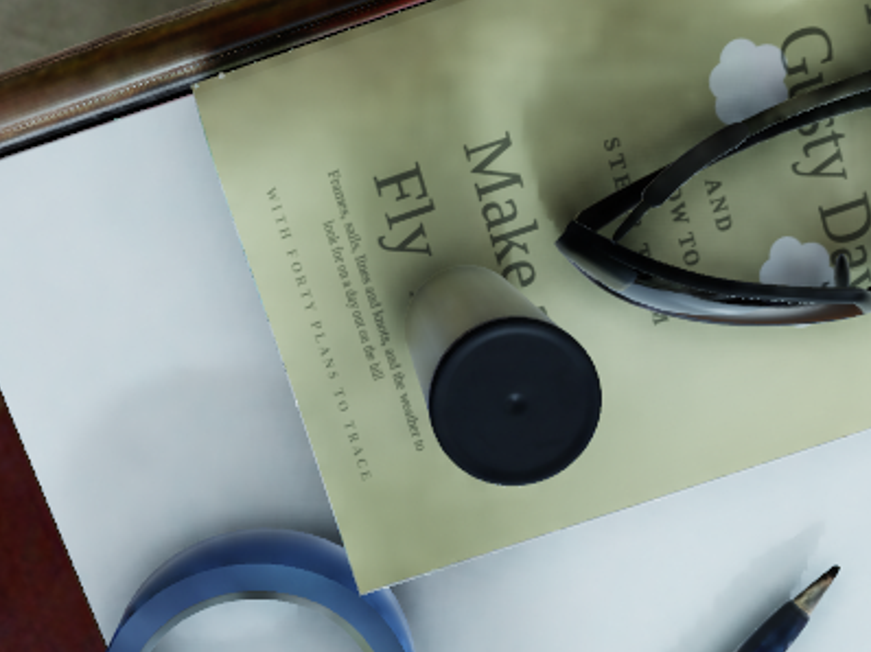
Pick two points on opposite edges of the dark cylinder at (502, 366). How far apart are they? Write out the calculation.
Actual size ≈ 3.1 cm
Edges: (437, 443), (547, 315)
Size in pixels = √((547 - 437)² + (443 - 315)²) = 169 px
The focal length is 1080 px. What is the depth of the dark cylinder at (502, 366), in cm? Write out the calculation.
Distance = focal length · actual size / size in pixels = 1080 · 3.1 / 169 = 19.8 cm
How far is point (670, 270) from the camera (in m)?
0.24
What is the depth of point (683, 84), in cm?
26.2
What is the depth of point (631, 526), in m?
0.32
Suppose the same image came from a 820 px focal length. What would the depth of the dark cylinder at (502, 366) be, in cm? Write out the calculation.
Distance = focal length · actual size / size in pixels = 820 · 3.1 / 169 = 15.0 cm
